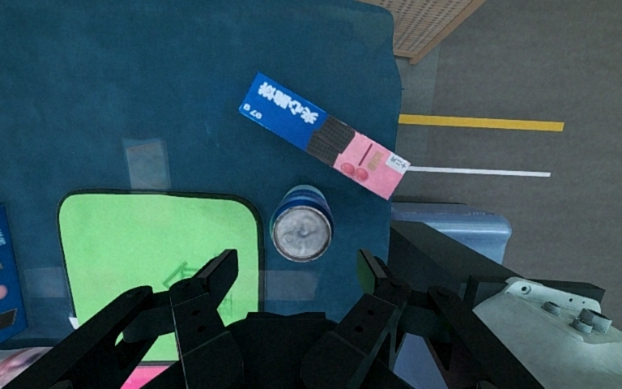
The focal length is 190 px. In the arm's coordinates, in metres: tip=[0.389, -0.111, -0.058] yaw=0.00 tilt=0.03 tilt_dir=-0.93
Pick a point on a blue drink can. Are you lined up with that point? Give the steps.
Blue drink can: at (301, 236)
Where the gripper would land: (299, 239)
Gap right in the picture ≈ 0.002 m
Gap up in the picture ≈ 0.003 m
Picture right, in the arm's axes = (cos(yaw), sin(yaw)) = (cos(0.00), sin(0.00)) = (1.000, 0.000)
Picture up, in the arm's axes = (-sin(yaw), cos(yaw)) = (0.000, 1.000)
Move = gap right × picture right + gap up × picture up = 0.002 × (1.000, 0.000) + 0.003 × (0.000, 1.000) = (0.002, 0.003) m
New position = tip + move = (0.389, -0.111) + (0.002, 0.003) = (0.391, -0.108) m
Length of the move = √(0.002² + 0.003²) = 0.004 m
Lined up (within 0.02 m)? 0.004 < 0.02, so yes
